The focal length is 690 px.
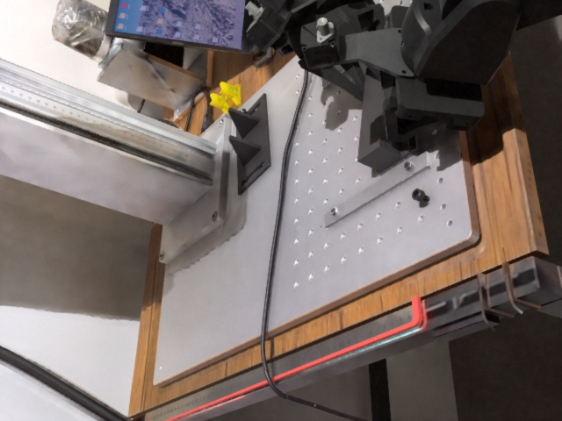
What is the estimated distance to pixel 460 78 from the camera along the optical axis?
485 mm

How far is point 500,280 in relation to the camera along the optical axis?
1.679ft

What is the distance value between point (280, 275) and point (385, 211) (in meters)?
0.165

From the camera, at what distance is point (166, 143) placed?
903mm

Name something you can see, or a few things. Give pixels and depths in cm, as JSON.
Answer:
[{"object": "black finned fixture plate", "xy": [257, 152], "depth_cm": 85.8}, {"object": "black usb cable", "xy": [277, 227], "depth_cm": 76.3}, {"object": "red strip", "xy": [416, 306], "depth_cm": 56.6}, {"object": "silver strip", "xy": [424, 157], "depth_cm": 59.2}, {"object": "silver column", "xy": [82, 162], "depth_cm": 87.3}]

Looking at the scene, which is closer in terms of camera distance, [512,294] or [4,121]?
[512,294]

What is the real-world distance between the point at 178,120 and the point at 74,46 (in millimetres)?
209

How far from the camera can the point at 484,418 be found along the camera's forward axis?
141.6 centimetres

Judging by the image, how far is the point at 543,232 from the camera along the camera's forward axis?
50.6 cm

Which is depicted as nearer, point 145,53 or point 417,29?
point 417,29

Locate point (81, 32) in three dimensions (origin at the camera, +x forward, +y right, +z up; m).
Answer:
(1.028, -0.300, 0.267)

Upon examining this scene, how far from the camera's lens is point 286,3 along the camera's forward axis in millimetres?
651

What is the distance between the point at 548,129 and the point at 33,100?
3.608ft

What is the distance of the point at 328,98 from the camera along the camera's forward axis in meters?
0.764

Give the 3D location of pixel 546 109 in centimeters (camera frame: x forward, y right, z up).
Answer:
(150.1, 58.2, 22.2)

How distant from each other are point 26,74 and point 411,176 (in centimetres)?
49.1

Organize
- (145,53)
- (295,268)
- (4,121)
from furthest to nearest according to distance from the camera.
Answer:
(145,53)
(4,121)
(295,268)

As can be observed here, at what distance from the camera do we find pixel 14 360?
946 mm
